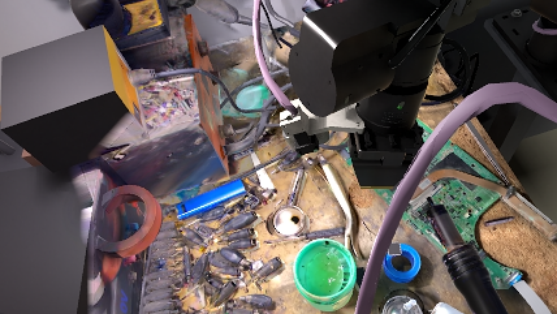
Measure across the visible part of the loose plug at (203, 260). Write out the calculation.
Actual size ≈ 4.5 cm
Edges: (192, 282), (210, 247)
Size in the image = √((210 - 192)² + (282 - 247)²) = 39 px
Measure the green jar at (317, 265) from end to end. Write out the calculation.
Actual size ≈ 7.5 cm
Edges: (301, 248), (349, 297)
Size in the image = √((349 - 301)² + (297 - 248)²) = 69 px
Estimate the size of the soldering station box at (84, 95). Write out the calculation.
Actual size ≈ 15.2 cm
Edges: (0, 124), (156, 72)
Size in the image = √((156 - 0)² + (124 - 72)²) = 164 px
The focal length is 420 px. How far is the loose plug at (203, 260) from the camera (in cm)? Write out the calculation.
Distance = focal length · actual size / size in the image = 420 · 4.5 / 39 = 48.5 cm
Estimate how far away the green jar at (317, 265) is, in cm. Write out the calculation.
Distance = focal length · actual size / size in the image = 420 · 7.5 / 69 = 45.7 cm
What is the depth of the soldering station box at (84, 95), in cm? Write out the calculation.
Distance = focal length · actual size / size in the image = 420 · 15.2 / 164 = 38.9 cm
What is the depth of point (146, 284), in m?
0.49
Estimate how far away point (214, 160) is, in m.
0.52
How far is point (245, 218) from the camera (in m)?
0.52
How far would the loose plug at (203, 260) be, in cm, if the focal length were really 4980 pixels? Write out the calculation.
Distance = focal length · actual size / size in the image = 4980 · 4.5 / 39 = 574.6 cm
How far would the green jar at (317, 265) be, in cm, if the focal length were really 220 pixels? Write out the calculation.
Distance = focal length · actual size / size in the image = 220 · 7.5 / 69 = 23.9 cm
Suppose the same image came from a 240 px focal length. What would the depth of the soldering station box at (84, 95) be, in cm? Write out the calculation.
Distance = focal length · actual size / size in the image = 240 · 15.2 / 164 = 22.2 cm
